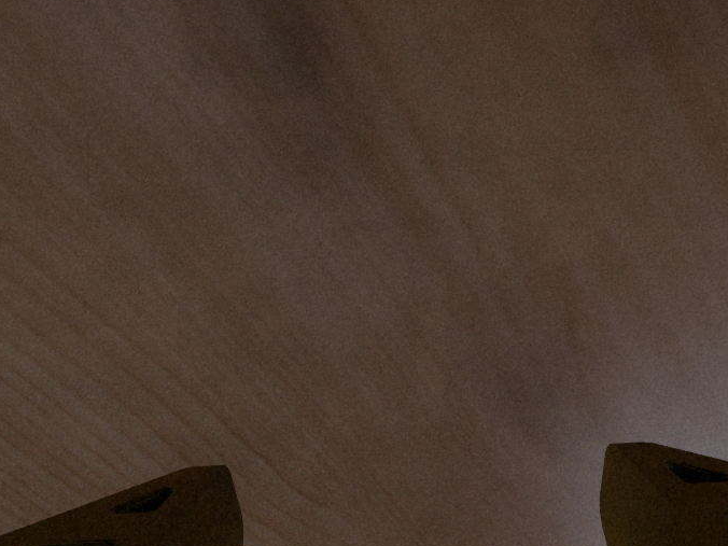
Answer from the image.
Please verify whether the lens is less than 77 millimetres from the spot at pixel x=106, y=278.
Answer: No
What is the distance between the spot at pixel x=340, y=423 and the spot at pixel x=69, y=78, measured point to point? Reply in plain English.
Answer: Looks like 105 millimetres.
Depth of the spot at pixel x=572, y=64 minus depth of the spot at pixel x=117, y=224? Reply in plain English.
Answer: Depth difference is -22 millimetres.
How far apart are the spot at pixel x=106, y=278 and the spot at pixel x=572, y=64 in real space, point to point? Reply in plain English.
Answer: Around 115 millimetres.
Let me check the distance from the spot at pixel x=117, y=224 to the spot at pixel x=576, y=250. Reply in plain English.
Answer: It comes to 105 millimetres.
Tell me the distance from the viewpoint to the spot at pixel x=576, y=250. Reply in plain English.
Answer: That's 157 millimetres.
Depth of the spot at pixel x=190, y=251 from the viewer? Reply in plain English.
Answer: Depth: 162 millimetres.
